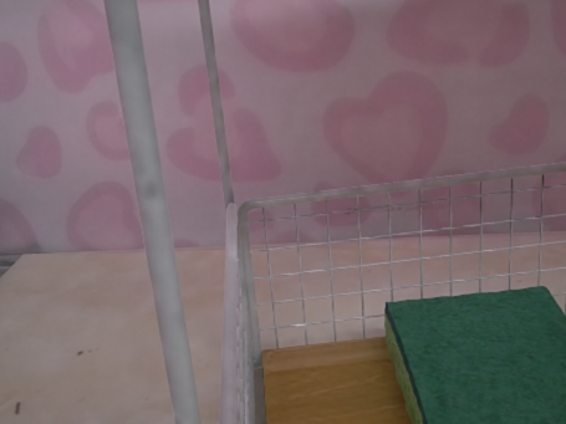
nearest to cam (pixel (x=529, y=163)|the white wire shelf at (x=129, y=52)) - The white wire shelf at (x=129, y=52).
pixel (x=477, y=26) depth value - 440mm.
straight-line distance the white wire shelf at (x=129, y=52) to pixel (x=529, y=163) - 401mm.
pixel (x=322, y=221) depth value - 496mm.
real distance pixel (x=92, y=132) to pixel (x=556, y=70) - 281mm.
